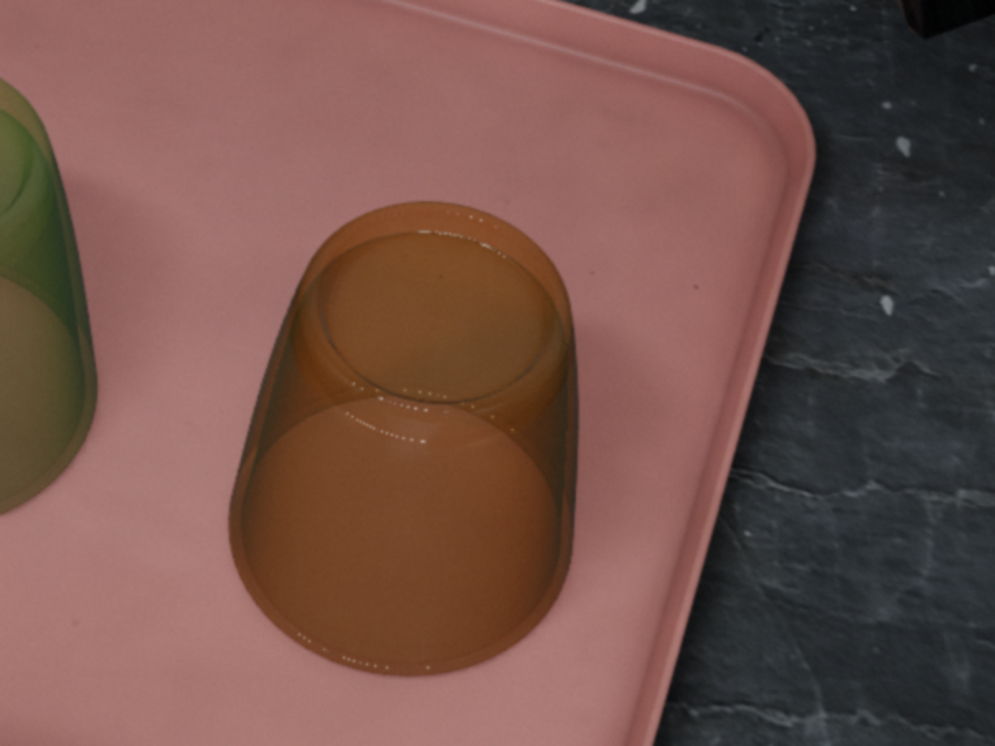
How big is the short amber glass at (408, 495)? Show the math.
Actual span ≈ 11.5 cm
Opposite edges: (365, 671), (480, 211)
Span in pixels = √((480 − 365)² + (671 − 211)²) = 474 px
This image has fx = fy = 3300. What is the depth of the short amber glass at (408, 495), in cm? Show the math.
Distance from the camera = focal length × actual span / span in pixels = 3300 × 11.5 / 474 = 80.1 cm
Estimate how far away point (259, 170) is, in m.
0.878
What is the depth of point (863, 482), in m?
0.849
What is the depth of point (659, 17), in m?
0.937
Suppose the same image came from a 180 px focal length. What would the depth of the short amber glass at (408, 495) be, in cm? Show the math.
Distance from the camera = focal length × actual span / span in pixels = 180 × 11.5 / 474 = 4.4 cm
